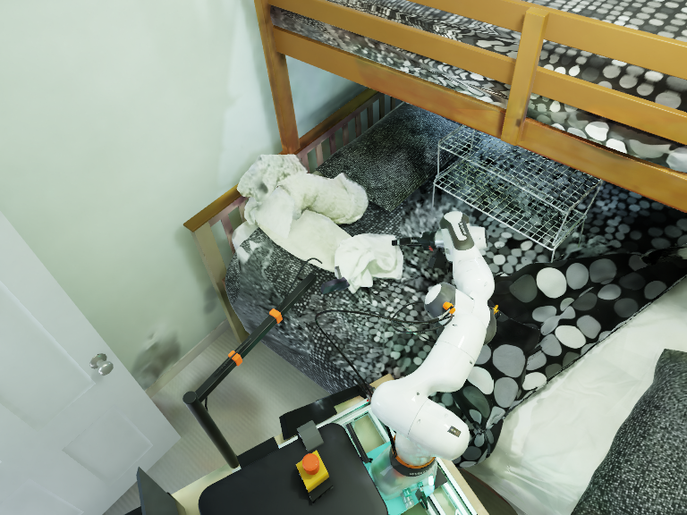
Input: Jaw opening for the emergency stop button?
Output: Approximately 0.2 feet.
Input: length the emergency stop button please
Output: It's 0.4 feet long.
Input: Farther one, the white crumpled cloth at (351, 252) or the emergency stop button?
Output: The white crumpled cloth is the farther one.
